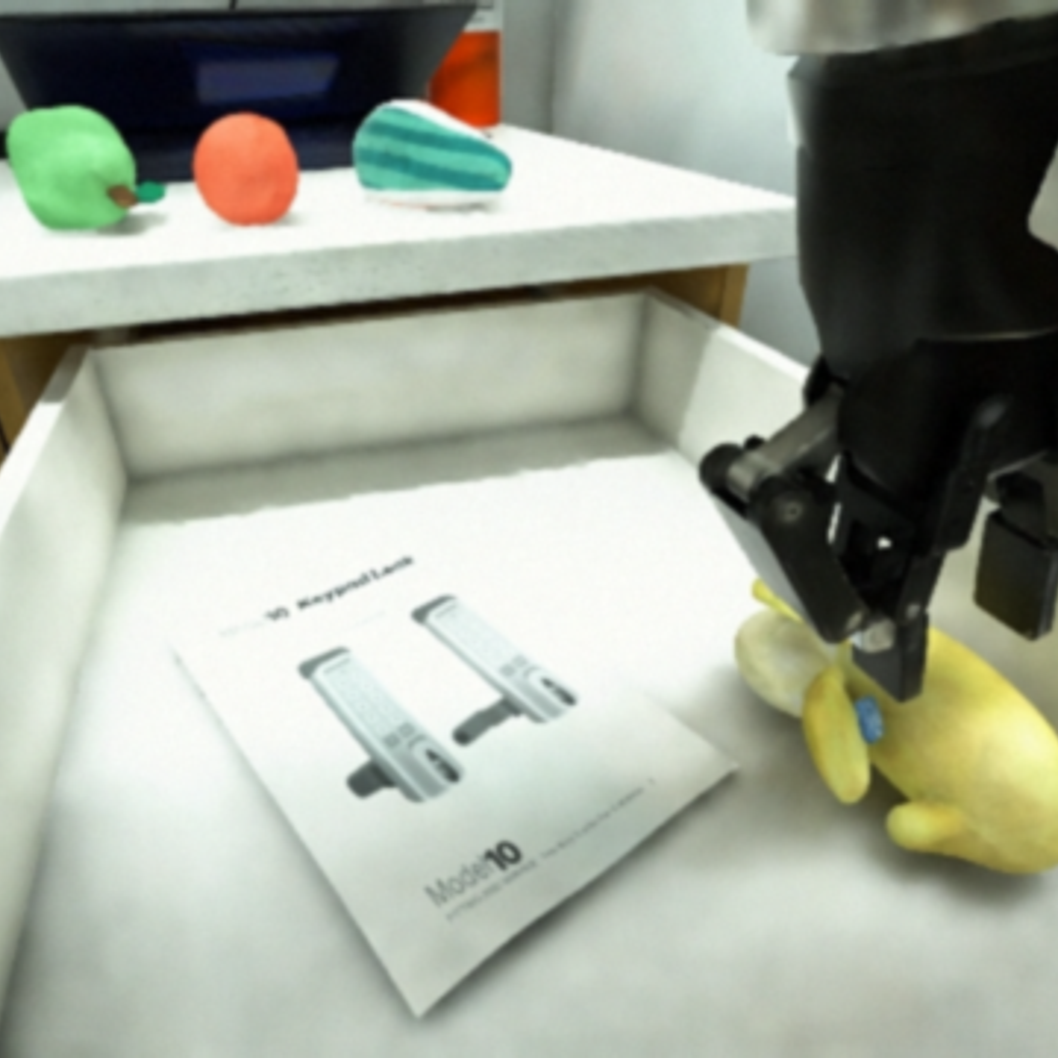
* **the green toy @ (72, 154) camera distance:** 0.39 m
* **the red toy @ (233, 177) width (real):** 0.05 m
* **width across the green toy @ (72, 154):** 0.06 m
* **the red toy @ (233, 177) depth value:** 0.39 m
